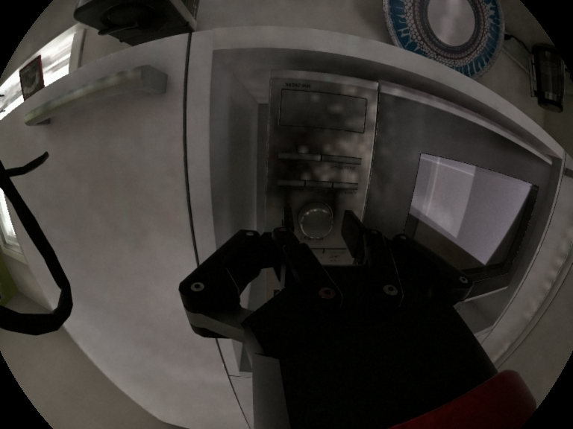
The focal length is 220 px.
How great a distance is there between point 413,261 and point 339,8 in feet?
1.977

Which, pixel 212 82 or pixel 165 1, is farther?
pixel 165 1

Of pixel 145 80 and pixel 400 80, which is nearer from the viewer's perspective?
pixel 145 80

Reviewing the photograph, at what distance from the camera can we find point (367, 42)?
0.118 m

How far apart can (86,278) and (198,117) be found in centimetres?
25.9

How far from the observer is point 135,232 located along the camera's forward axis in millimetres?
170

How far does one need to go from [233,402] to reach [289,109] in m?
0.517

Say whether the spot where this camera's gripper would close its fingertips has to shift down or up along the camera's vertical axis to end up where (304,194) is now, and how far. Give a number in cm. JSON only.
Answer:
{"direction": "up", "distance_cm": 2.0}

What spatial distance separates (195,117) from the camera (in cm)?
13.7

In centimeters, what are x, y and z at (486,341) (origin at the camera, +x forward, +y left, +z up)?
(32.5, -52.0, -33.0)

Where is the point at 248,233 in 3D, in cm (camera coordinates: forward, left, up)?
(11.7, 2.0, -1.0)

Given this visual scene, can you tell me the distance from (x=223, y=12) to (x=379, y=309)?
0.638 meters

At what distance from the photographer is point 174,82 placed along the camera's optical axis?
0.125 metres

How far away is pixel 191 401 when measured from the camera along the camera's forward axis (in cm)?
34.2

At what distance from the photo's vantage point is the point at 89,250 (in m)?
0.177

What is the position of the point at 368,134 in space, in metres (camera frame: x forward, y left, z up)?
(0.160, -0.066, 0.065)

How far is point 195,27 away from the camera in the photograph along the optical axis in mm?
336

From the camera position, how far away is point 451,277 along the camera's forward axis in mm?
82

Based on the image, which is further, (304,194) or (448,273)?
(304,194)

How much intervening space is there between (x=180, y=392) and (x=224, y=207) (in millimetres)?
442

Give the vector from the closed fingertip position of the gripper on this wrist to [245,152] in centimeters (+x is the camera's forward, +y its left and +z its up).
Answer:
(14.8, 8.7, 9.8)

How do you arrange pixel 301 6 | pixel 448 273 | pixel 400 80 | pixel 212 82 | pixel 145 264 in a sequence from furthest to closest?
pixel 301 6 > pixel 145 264 > pixel 400 80 > pixel 212 82 > pixel 448 273

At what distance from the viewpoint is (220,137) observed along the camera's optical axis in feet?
0.567

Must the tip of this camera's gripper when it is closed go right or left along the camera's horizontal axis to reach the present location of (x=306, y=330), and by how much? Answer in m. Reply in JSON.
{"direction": "left", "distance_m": 0.018}

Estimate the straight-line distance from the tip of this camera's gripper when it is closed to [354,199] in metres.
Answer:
0.039

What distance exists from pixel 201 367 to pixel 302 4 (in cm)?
77.8

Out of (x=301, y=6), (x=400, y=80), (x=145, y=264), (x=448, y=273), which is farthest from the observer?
(x=301, y=6)
